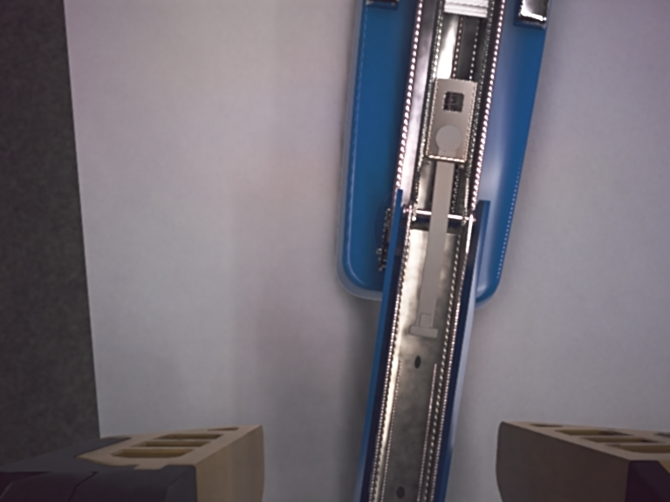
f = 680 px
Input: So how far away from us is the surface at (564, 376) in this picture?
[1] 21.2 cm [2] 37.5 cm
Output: [1] 21.2 cm
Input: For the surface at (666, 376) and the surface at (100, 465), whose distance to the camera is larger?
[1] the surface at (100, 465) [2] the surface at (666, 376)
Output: [2] the surface at (666, 376)
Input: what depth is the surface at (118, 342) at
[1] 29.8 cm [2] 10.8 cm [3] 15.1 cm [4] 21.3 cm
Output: [4] 21.3 cm
